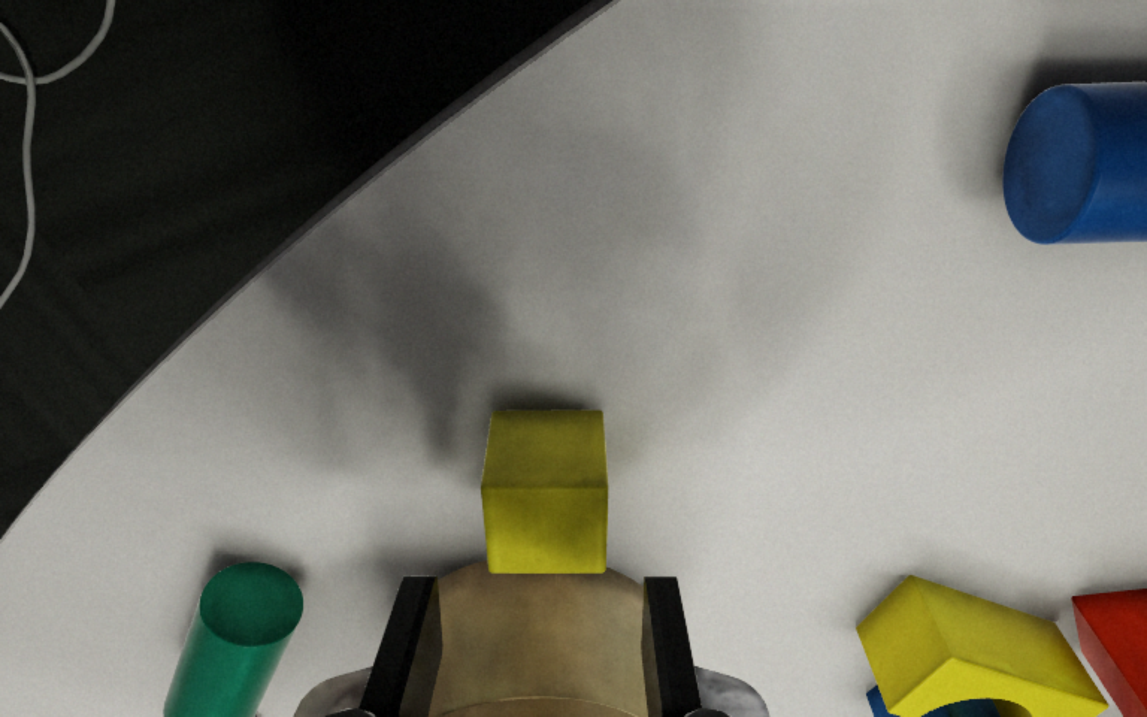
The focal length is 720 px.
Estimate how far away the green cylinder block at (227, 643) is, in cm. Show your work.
Physical size ~ 2.8 cm
Opposite edges: (188, 630), (279, 662)
Size in pixels = sqrt((279 - 188)**2 + (662 - 630)**2) = 96 px
Distance from the camera = focal length * physical size / size in pixels = 720 * 2.8 / 96 = 21.0 cm
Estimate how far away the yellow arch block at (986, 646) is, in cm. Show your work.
Physical size ~ 6.6 cm
Opposite edges: (862, 646), (1070, 646)
Size in pixels = 1070 - 862 = 208 px
Distance from the camera = focal length * physical size / size in pixels = 720 * 6.6 / 208 = 22.8 cm
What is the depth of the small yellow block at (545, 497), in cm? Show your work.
Physical size ~ 4.1 cm
Opposite edges: (545, 411), (545, 573)
Size in pixels = 573 - 411 = 162 px
Distance from the camera = focal length * physical size / size in pixels = 720 * 4.1 / 162 = 18.2 cm
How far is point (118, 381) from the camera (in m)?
1.033
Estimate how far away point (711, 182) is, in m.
0.159
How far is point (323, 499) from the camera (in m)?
0.210
